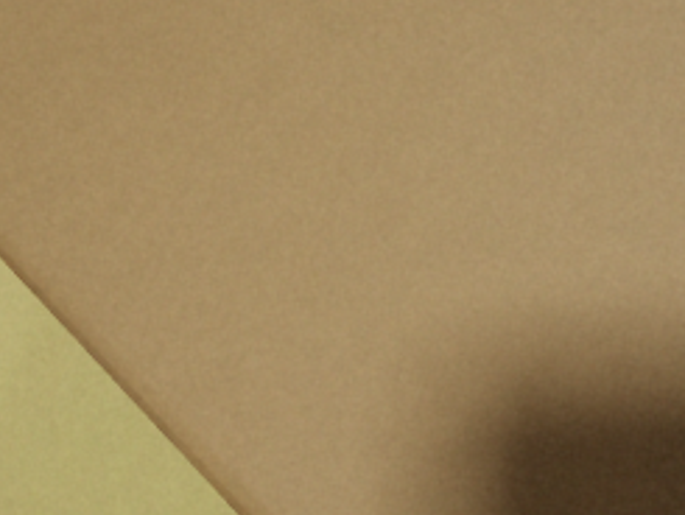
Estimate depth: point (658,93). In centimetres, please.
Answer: It's 10.7 centimeters away.
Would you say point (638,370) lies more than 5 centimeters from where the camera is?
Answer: yes
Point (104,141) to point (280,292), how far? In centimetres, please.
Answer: 2.7 centimeters
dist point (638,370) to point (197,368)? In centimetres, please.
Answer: Looks like 3.6 centimeters.
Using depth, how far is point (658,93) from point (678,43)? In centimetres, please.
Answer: Approximately 0.6 centimeters.
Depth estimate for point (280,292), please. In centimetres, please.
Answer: Maybe 10.8 centimeters.
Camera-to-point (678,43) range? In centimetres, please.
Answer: 10.9 centimeters from the camera.
